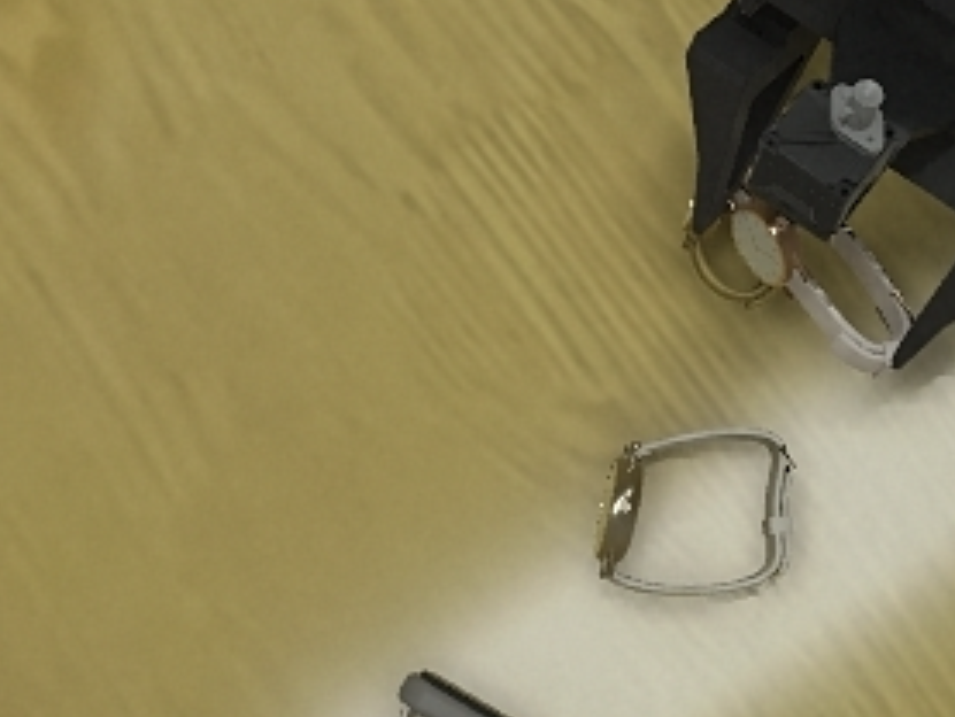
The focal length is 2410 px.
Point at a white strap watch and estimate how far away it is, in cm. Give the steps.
Position in the image: (780, 525)
Edges: (600, 511), (788, 511)
Apparent size = 788 - 600 = 188 px
True size ≈ 5.9 cm
Distance = focal length · true size / apparent size = 2410 · 5.9 / 188 = 75.6 cm
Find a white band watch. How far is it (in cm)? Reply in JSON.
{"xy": [756, 225], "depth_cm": 70.7}
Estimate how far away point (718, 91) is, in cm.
66.4
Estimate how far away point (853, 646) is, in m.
0.745
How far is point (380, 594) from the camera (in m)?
0.761
